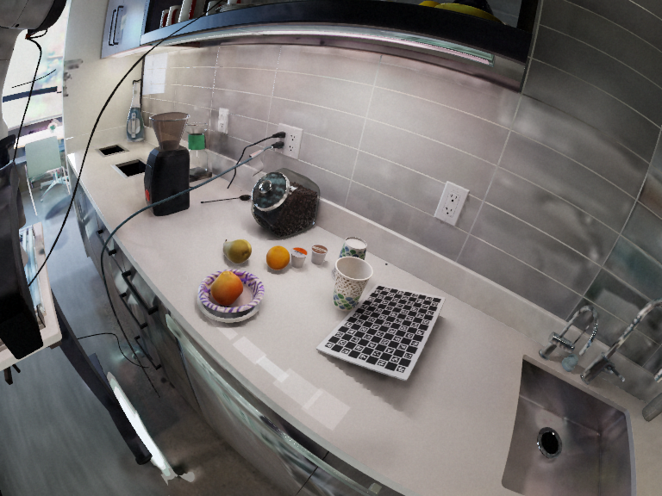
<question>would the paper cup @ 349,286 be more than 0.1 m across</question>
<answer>No</answer>
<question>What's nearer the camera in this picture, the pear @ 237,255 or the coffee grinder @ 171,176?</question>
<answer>The pear</answer>
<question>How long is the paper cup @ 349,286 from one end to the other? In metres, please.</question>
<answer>About 0.129 m</answer>
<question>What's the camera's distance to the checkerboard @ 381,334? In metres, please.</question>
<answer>About 0.586 m</answer>
